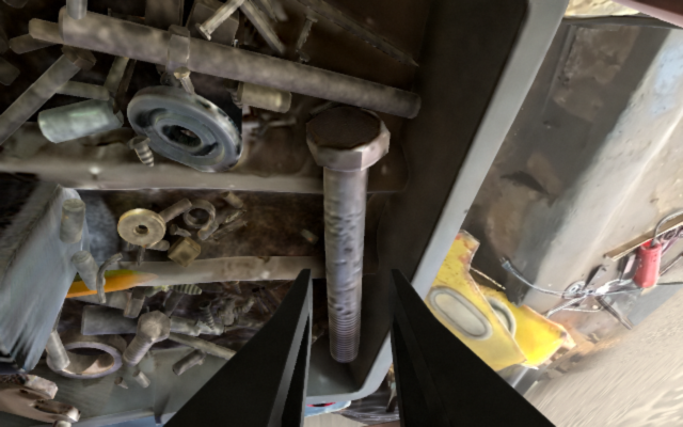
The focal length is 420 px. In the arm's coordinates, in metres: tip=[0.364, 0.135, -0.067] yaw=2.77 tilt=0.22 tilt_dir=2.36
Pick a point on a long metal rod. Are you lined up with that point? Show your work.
Long metal rod: at (224, 61)
Where the gripper would land: (340, 245)
Offset right in the picture ≈ -0.030 m
Offset up in the picture ≈ 0.071 m
Picture right, in the arm's axes = (cos(yaw), sin(yaw)) = (cos(2.77), sin(2.77)) = (-0.932, 0.363)
Picture up, in the arm's axes = (-sin(yaw), cos(yaw)) = (-0.363, -0.932)
Move = offset right × picture right + offset up × picture up = -0.030 × (-0.932, 0.363) + 0.071 × (-0.363, -0.932) = (0.002, -0.077) m
Target = tip + move = (0.364, 0.135) + (0.002, -0.077) = (0.366, 0.058) m
Distance to move = √(0.002² + (-0.077)²) = 0.077 m
Lined up (within 0.02 m)? 0.077 ≥ 0.02, so no
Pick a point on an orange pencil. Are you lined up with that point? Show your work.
Orange pencil: at (115, 279)
Where the gripper would land: (340, 245)
Offset right in the picture ≈ -0.085 m
Offset up in the picture ≈ -0.007 m
Picture right, in the arm's axes = (cos(yaw), sin(yaw)) = (cos(2.77), sin(2.77)) = (-0.932, 0.363)
Picture up, in the arm's axes = (-sin(yaw), cos(yaw)) = (-0.363, -0.932)
Move = offset right × picture right + offset up × picture up = -0.085 × (-0.932, 0.363) + (-0.007) × (-0.363, -0.932) = (0.082, -0.024) m
Target = tip + move = (0.364, 0.135) + (0.082, -0.024) = (0.446, 0.111) m
Distance to move = √(0.082² + (-0.024)²) = 0.085 m
Lined up (within 0.02 m)? 0.085 ≥ 0.02, so no
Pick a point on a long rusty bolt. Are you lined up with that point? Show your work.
Long rusty bolt: at (347, 159)
Where the gripper would land: (340, 245)
Offset right in the picture ≈ 0.001 m
Offset up in the picture ≈ 0.043 m
Picture right, in the arm's axes = (cos(yaw), sin(yaw)) = (cos(2.77), sin(2.77)) = (-0.932, 0.363)
Picture up, in the arm's axes = (-sin(yaw), cos(yaw)) = (-0.363, -0.932)
Move = offset right × picture right + offset up × picture up = 0.001 × (-0.932, 0.363) + 0.043 × (-0.363, -0.932) = (-0.017, -0.040) m
Target = tip + move = (0.364, 0.135) + (-0.017, -0.040) = (0.347, 0.095) m
Distance to move = √((-0.017)² + (-0.040)²) = 0.043 m
Lined up (within 0.02 m)? 0.043 ≥ 0.02, so no
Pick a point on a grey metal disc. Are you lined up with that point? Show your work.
Grey metal disc: at (167, 107)
Where the gripper would land: (340, 245)
Offset right in the picture ≈ -0.047 m
Offset up in the picture ≈ 0.061 m
Picture right, in the arm's axes = (cos(yaw), sin(yaw)) = (cos(2.77), sin(2.77)) = (-0.932, 0.363)
Picture up, in the arm's axes = (-sin(yaw), cos(yaw)) = (-0.363, -0.932)
Move = offset right × picture right + offset up × picture up = -0.047 × (-0.932, 0.363) + 0.061 × (-0.363, -0.932) = (0.022, -0.074) m
Target = tip + move = (0.364, 0.135) + (0.022, -0.074) = (0.386, 0.061) m
Distance to move = √(0.022² + (-0.074)²) = 0.077 m
Lined up (within 0.02 m)? 0.077 ≥ 0.02, so no
